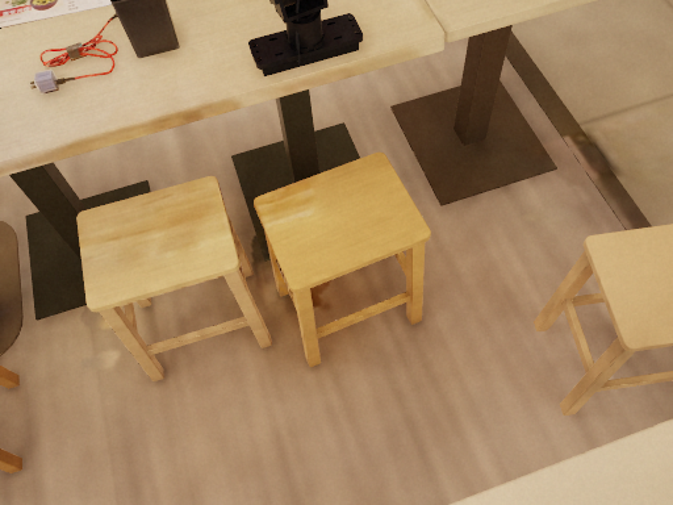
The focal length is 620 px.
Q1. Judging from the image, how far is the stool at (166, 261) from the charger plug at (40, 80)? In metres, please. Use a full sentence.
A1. The straight-line distance between the stool at (166, 261) and the charger plug at (40, 80) is 0.41 meters.

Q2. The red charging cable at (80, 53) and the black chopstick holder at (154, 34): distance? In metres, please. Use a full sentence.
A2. The actual distance between the red charging cable at (80, 53) and the black chopstick holder at (154, 34) is close to 0.15 meters.

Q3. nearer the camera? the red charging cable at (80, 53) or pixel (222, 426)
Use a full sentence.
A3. In the comparison between the red charging cable at (80, 53) and pixel (222, 426), the closer to the camera is the red charging cable at (80, 53).

